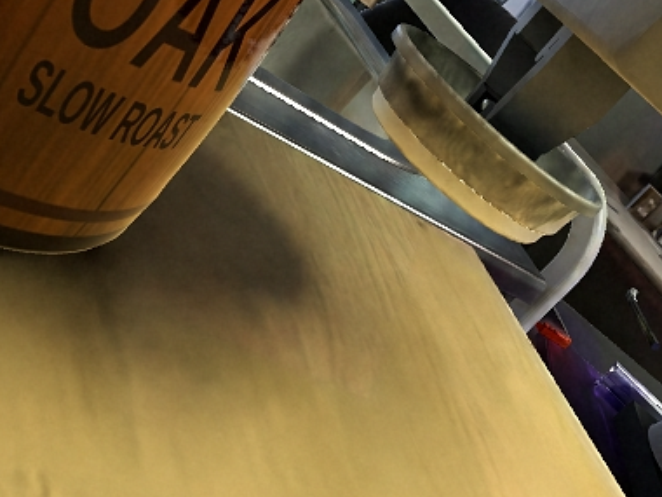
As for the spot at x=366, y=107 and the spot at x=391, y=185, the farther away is the spot at x=366, y=107.
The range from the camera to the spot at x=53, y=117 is 16.0 cm.
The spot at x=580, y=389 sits 61.6 cm from the camera.
